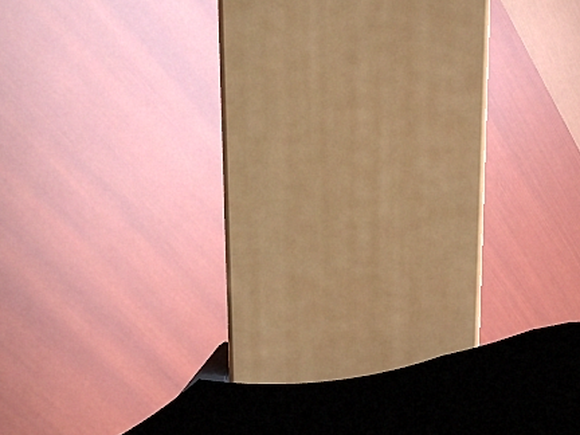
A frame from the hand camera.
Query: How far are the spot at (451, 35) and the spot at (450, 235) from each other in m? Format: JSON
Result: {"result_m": 0.03}
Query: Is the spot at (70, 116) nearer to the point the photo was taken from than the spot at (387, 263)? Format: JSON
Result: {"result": false}
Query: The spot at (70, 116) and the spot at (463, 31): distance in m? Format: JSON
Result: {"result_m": 0.13}
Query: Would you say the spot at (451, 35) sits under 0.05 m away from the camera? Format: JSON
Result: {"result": false}
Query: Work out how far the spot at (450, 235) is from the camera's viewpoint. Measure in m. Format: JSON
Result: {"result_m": 0.11}
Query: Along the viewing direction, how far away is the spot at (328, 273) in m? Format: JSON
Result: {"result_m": 0.11}
